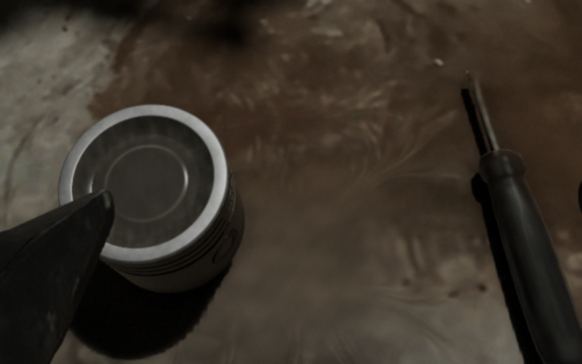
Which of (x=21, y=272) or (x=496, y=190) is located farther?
(x=496, y=190)

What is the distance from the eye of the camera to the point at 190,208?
20.7cm

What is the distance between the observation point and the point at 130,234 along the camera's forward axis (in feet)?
0.67

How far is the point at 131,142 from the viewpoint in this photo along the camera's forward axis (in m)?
0.22

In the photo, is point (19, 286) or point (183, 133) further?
point (183, 133)

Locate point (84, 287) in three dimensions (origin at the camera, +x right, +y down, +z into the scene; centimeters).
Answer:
(-3.9, 2.0, 11.2)

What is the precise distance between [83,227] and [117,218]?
0.320ft

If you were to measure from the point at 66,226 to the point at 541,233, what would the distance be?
18.3 cm

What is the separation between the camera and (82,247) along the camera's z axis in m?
0.11

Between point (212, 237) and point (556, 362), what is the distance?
0.13 m

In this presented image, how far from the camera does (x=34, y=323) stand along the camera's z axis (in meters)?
0.09

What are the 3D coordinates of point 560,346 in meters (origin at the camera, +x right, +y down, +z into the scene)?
(0.096, 0.059, 0.209)

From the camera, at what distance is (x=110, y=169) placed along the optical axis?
0.702 ft

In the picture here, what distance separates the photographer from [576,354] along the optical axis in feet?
0.68

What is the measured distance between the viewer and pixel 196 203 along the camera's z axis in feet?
0.68

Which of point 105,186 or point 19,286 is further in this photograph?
point 105,186
